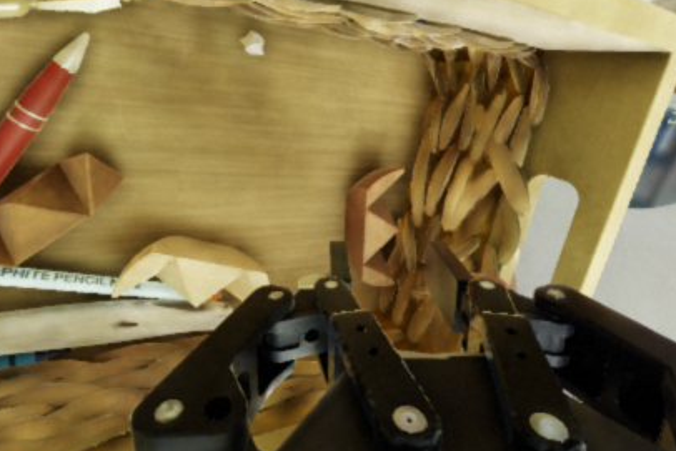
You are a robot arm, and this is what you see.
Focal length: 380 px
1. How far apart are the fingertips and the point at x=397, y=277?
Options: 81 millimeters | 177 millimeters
81 millimeters
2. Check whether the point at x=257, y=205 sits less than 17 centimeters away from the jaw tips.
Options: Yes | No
Yes
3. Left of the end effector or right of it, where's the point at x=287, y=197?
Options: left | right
left
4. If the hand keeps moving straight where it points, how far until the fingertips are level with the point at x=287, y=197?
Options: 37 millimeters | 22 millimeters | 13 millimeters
37 millimeters
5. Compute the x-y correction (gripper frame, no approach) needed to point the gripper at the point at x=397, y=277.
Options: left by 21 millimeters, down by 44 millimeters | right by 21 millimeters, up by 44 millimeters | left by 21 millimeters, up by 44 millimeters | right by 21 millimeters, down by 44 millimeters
right by 21 millimeters, down by 44 millimeters
